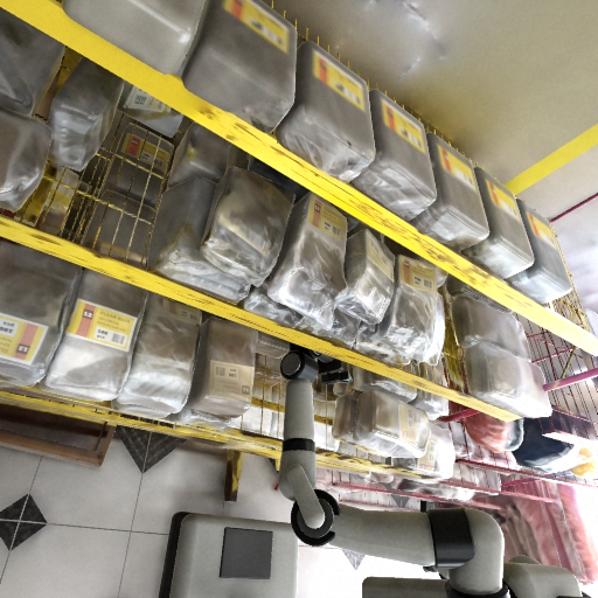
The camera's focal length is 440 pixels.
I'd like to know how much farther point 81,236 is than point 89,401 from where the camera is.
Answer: 0.201 meters
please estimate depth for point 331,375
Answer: 1.039 meters
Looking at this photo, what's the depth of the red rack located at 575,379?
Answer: 1.064 meters
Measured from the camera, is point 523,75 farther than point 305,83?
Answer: yes
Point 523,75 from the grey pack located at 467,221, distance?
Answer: 0.403 meters
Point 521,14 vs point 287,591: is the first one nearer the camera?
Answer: yes
